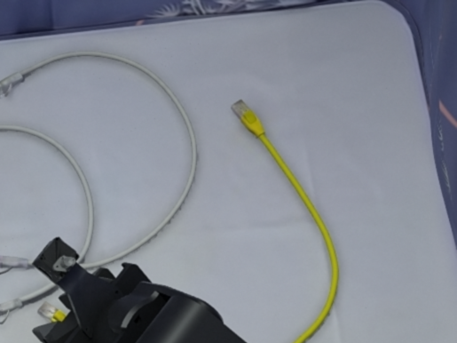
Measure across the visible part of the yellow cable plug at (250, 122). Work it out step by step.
True span ≈ 4.0 cm
Edges: (235, 102), (260, 135)
Span in the image = √((260 − 235)² + (135 − 102)²) = 41 px
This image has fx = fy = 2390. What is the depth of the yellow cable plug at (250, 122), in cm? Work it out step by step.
Distance from the camera = focal length × true span / span in the image = 2390 × 4.0 / 41 = 233.2 cm
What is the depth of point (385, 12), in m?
2.227
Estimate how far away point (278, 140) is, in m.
2.175
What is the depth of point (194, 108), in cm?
218.6
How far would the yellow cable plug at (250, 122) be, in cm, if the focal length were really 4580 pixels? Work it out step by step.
Distance from the camera = focal length × true span / span in the image = 4580 × 4.0 / 41 = 446.8 cm
